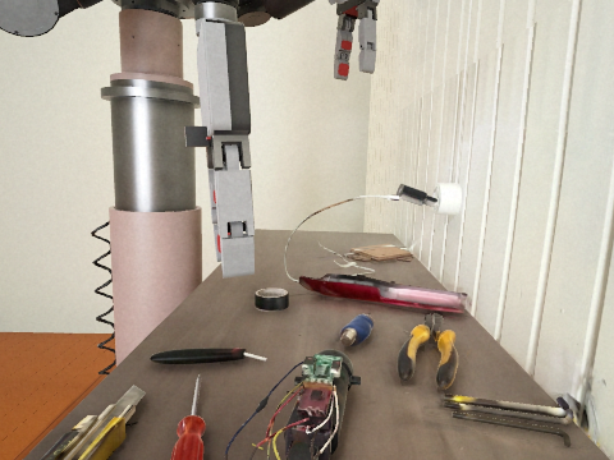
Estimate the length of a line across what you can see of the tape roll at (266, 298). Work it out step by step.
True size ~ 4.6 cm
Edge pixels: (254, 299), (288, 299)
Size in the image = 288 - 254 = 34 px
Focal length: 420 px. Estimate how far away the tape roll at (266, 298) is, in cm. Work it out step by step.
Depth = focal length * true size / size in the image = 420 * 4.6 / 34 = 56.8 cm
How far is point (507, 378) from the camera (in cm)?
41.8
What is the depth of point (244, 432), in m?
0.319
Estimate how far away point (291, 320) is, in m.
0.545
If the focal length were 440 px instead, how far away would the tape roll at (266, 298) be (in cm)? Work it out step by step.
Depth = focal length * true size / size in the image = 440 * 4.6 / 34 = 59.5 cm
